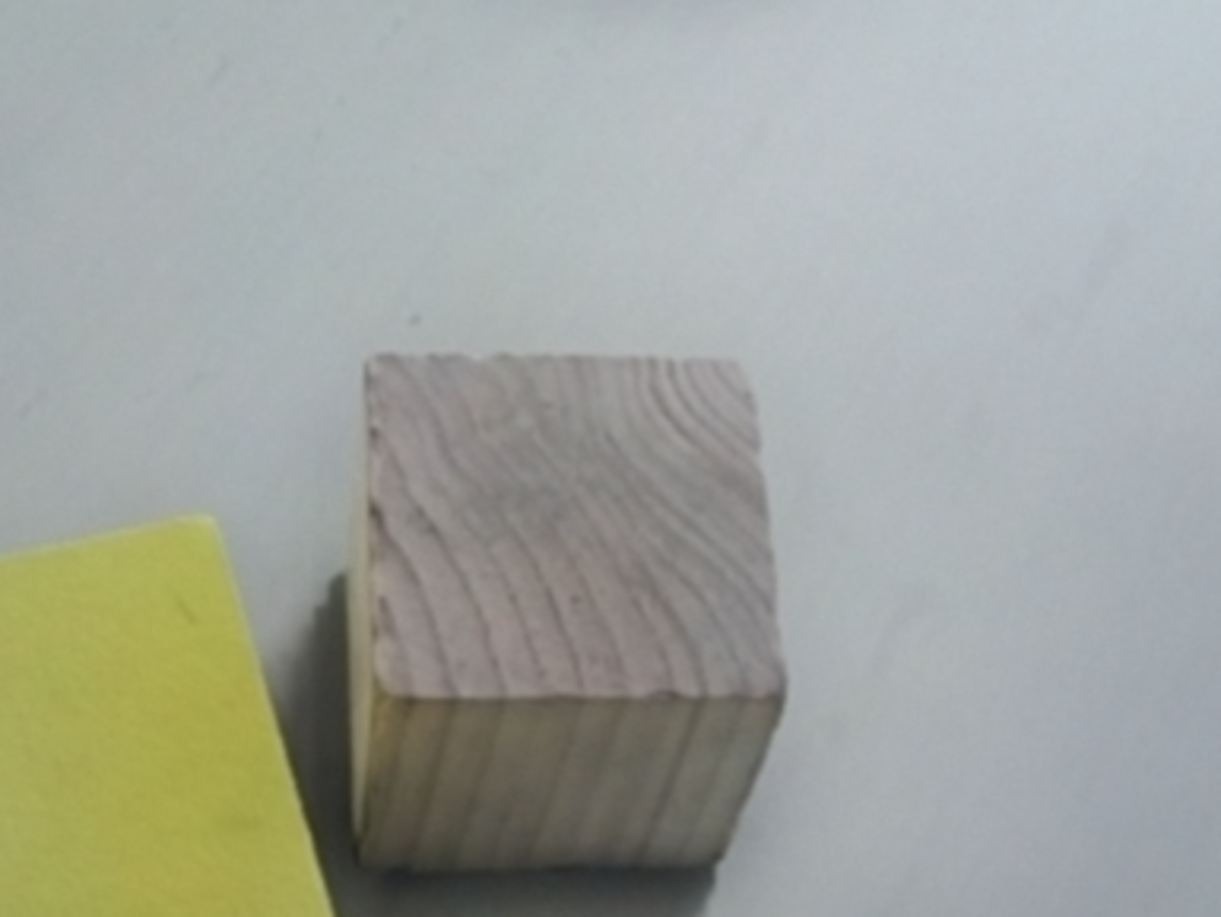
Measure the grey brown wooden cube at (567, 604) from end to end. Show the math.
Real size ≈ 6.8 cm
Edge pixels: (567, 356), (567, 869)
Apparent size = 869 - 356 = 513 px
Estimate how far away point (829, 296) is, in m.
0.396
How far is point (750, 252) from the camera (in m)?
0.398
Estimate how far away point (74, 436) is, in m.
0.365
